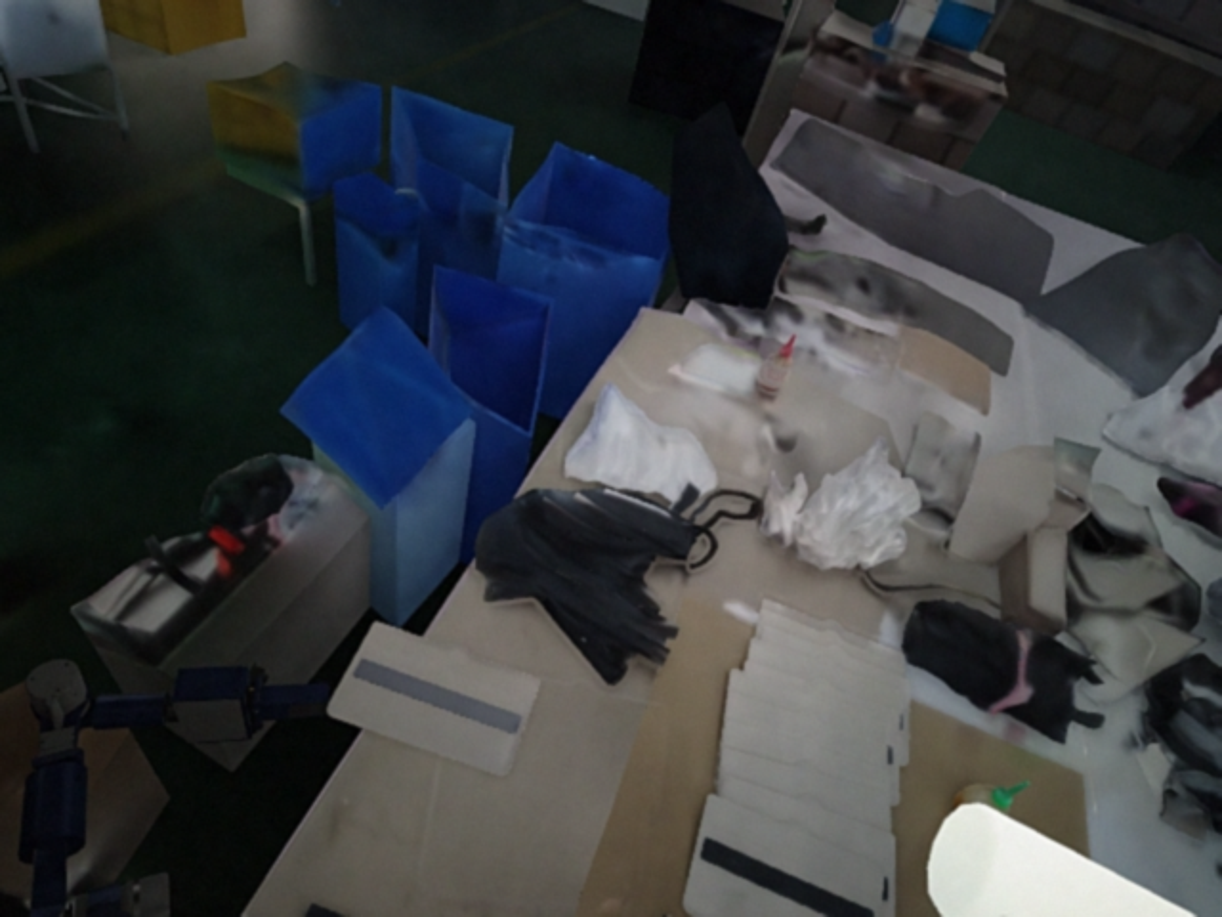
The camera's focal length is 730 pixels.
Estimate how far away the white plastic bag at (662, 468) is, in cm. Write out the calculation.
Real span ~ 28.0 cm
Edges: (586, 428), (707, 492)
Apparent span = sqrt((707 - 586)**2 + (492 - 428)**2) = 137 px
Depth = focal length * real span / apparent span = 730 * 28.0 / 137 = 149.2 cm
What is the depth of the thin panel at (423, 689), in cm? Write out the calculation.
Real span ~ 27.9 cm
Edges: (351, 664), (524, 725)
Apparent span = sqrt((524 - 351)**2 + (725 - 664)**2) = 183 px
Depth = focal length * real span / apparent span = 730 * 27.9 / 183 = 111.3 cm
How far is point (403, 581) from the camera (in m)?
1.827
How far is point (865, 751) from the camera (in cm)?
119.8
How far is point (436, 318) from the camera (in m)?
1.964
